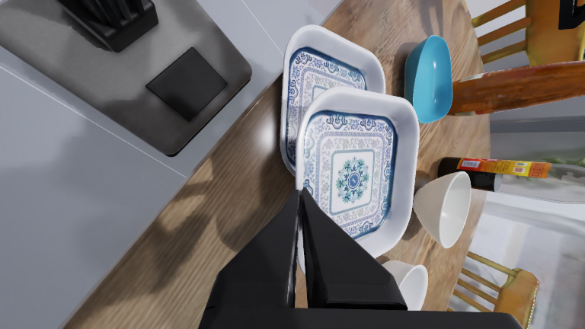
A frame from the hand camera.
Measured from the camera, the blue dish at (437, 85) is 33 cm away.
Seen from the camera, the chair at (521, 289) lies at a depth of 88 cm.
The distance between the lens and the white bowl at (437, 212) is 28 cm.
